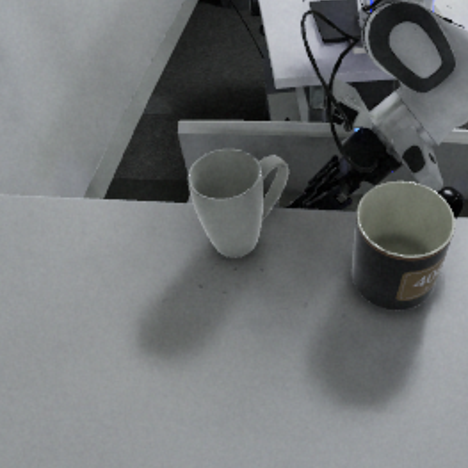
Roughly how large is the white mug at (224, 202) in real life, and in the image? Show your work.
Real size ≈ 9.0 cm
Endpoints: (208, 235), (249, 153)
Size in the image = √((249 − 208)² + (235 − 153)²) = 92 px
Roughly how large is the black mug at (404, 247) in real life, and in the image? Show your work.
Real size ≈ 12.1 cm
Endpoints: (396, 309), (413, 183)
Size in the image = √((413 − 396)² + (309 − 183)²) = 127 px
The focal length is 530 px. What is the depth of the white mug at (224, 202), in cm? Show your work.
Distance = focal length × real size / size in the image = 530 × 9.0 / 92 = 51.8 cm
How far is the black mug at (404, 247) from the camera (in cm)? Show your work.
Distance = focal length × real size / size in the image = 530 × 12.1 / 127 = 50.5 cm
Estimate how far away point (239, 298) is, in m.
0.52
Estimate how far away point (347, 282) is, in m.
0.52
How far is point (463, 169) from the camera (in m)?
0.78
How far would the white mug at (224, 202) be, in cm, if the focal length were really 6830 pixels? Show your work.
Distance = focal length × real size / size in the image = 6830 × 9.0 / 92 = 668.2 cm
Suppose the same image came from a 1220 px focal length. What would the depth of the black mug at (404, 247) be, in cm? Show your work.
Distance = focal length × real size / size in the image = 1220 × 12.1 / 127 = 116.2 cm
